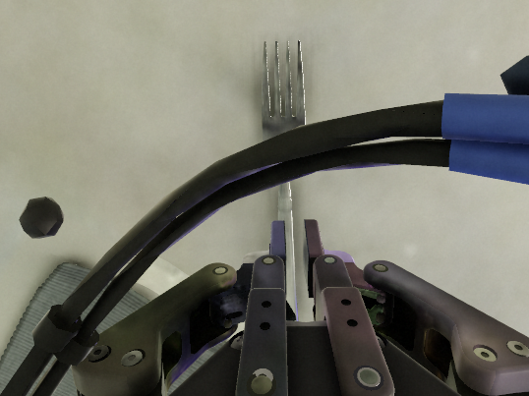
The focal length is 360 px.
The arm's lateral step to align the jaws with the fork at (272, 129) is 0.4 inches to the left.
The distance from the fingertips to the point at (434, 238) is 4.0 inches.
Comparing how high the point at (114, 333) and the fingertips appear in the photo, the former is lower.
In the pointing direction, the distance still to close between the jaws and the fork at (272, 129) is 1.5 inches.
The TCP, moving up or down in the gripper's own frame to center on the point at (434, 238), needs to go 0.8 inches down.
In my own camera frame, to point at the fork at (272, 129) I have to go up.
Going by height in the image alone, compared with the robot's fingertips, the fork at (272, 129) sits higher.
